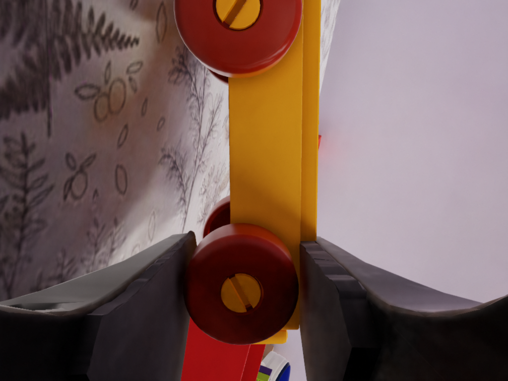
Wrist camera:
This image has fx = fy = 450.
Operator: Determine the axial distance between the fingertips and the spot at pixel 404,56.
Robot: About 32.0cm.
Operator: side-to-side offset of the spot at pixel 404,56 from fingertips
Robot: Right: 14.9cm.
Operator: How far is the spot at pixel 425,44 from my fingertips?
Robot: About 37.7cm.
Operator: Along the tool's pointing axis, how far past the tip is the spot at pixel 411,138?
Robot: About 28.2cm.
Operator: The spot at pixel 411,138 is to the right of the end effector, true? Reply YES or NO.
Robot: YES.
